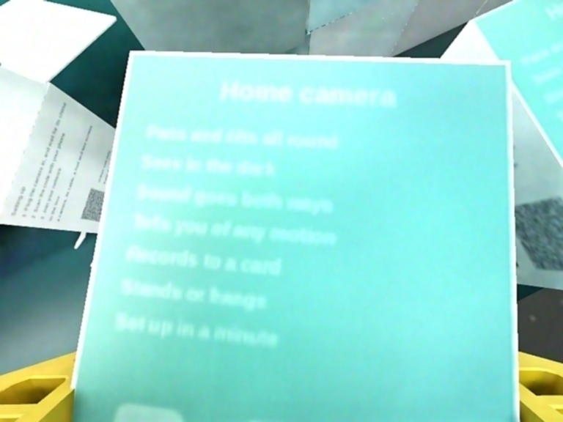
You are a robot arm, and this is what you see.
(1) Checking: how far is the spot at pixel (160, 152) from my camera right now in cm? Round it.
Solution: 7 cm.
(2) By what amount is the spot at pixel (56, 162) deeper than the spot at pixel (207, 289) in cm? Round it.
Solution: 14 cm.
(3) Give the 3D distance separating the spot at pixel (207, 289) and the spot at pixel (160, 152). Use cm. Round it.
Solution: 3 cm.
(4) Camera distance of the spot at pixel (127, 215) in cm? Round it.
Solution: 7 cm.
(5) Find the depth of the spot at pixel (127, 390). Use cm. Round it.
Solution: 6 cm.
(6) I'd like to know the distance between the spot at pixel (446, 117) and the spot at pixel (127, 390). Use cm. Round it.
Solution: 9 cm.
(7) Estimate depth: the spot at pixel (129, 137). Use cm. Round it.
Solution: 7 cm.
